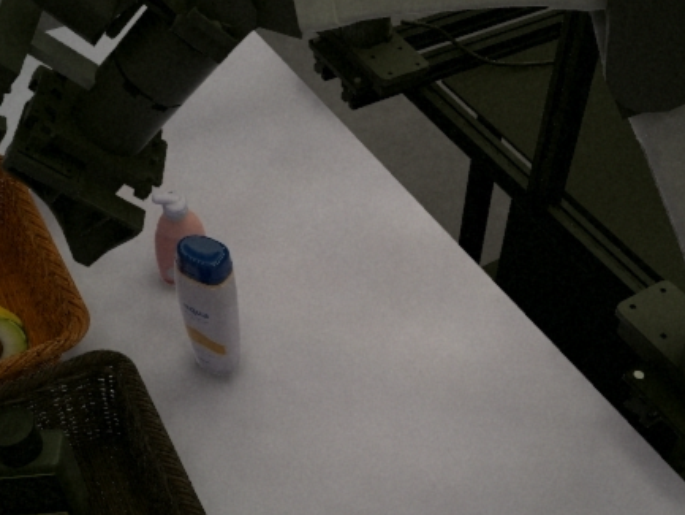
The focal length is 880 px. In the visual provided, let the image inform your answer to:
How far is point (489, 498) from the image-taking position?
29.94 inches

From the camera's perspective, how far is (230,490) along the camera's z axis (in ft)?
2.51

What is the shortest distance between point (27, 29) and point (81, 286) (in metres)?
0.41

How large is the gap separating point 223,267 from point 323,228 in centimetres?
26.6

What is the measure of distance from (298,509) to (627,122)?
652 mm

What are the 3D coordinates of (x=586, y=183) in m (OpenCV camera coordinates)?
(0.286, -0.087, 1.017)

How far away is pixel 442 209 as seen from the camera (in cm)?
206.6

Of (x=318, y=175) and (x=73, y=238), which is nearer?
(x=73, y=238)

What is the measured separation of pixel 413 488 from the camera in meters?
0.77

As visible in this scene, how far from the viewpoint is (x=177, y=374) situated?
0.85 m

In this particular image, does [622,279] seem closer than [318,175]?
Yes

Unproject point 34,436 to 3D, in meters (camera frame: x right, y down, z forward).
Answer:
(-0.224, 0.130, 0.651)

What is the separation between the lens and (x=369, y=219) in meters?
0.99

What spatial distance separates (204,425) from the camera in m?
0.81

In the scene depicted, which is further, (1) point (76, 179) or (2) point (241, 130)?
(2) point (241, 130)

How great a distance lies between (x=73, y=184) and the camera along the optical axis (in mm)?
580

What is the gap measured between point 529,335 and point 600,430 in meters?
0.12
